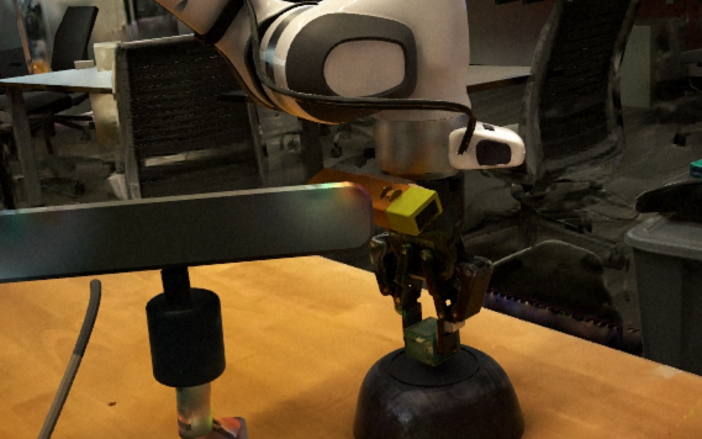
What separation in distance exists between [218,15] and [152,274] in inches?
26.74

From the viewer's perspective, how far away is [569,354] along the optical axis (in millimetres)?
995

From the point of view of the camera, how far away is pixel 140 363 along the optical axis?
1068 mm

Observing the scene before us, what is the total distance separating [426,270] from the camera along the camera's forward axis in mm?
806

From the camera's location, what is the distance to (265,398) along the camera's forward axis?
958 millimetres

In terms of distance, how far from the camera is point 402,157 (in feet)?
2.479

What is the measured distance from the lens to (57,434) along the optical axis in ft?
3.026

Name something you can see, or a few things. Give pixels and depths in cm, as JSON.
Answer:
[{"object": "black bowl", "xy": [423, 426], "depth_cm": 80.3}]

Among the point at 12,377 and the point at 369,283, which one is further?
the point at 369,283

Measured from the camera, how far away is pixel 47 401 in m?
0.994

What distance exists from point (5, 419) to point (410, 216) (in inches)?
21.73

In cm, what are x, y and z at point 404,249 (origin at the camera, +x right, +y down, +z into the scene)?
(4.9, 2.8, 82.1)

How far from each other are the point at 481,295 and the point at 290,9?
302mm

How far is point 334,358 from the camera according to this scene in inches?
40.80

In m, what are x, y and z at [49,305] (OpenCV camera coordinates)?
(-0.434, 0.124, 1.272)

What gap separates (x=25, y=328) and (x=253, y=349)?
0.346 meters

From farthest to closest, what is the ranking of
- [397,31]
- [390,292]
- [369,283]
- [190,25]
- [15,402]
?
[369,283]
[15,402]
[390,292]
[190,25]
[397,31]

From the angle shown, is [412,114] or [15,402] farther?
[15,402]
